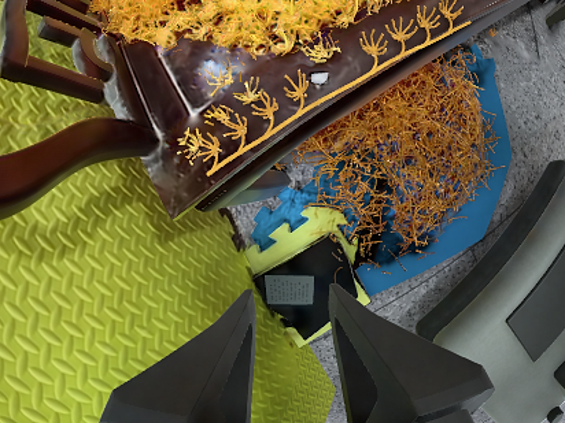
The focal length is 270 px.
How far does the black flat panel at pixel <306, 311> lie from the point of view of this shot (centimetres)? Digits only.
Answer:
52.3
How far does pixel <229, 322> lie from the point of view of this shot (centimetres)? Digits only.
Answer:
7.6
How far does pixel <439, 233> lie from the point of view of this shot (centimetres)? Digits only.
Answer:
47.9
